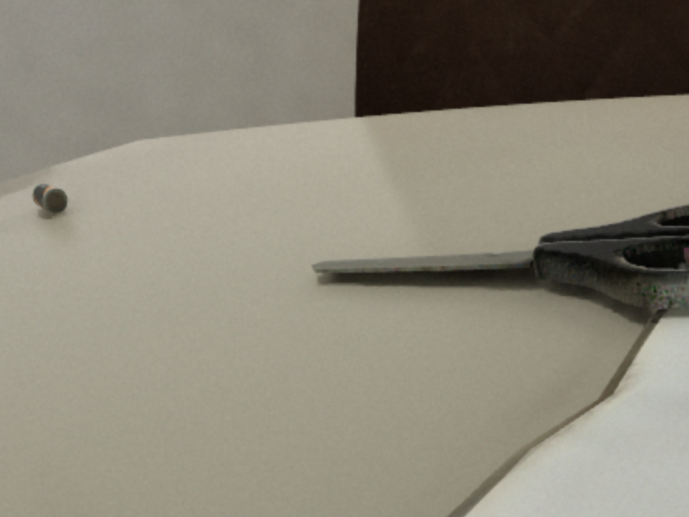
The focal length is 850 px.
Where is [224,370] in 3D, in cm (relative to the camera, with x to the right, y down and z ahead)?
(-2.5, 2.3, 17.3)

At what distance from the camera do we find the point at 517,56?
601 millimetres

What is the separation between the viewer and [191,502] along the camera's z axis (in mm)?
122

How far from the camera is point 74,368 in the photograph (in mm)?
194

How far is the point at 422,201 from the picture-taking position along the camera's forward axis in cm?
28.8

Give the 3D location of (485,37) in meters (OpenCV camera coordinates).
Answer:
(0.104, -0.167, 0.623)

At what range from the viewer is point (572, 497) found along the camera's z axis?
3.78 inches

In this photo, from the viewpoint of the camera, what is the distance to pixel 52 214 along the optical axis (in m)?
0.462

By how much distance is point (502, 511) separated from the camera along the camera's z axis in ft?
0.321

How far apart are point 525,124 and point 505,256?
9.61 inches

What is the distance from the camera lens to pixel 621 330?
14.7cm

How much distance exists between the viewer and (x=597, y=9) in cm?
54.8

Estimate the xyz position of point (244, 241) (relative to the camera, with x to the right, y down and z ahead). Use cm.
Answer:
(-3.4, -0.6, 28.6)
